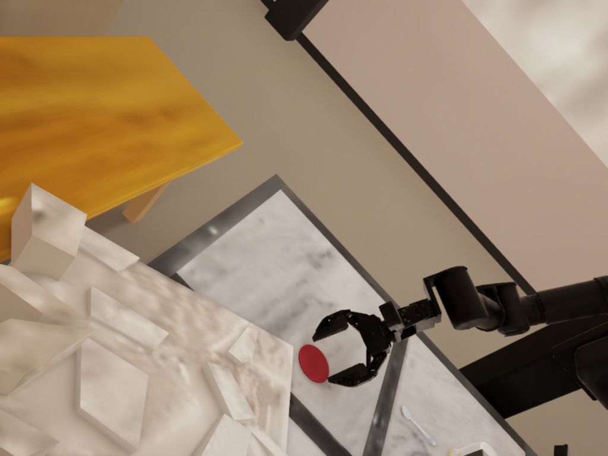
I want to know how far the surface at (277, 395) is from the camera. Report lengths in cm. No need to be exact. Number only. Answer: 86
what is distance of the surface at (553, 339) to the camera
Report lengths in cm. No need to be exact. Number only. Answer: 140
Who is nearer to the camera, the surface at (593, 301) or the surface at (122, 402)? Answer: surface at (122, 402)
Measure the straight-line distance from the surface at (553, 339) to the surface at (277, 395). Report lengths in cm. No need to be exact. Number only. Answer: 99
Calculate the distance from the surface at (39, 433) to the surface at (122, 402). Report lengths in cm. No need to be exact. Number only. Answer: 13
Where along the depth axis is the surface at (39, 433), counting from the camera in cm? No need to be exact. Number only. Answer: 49
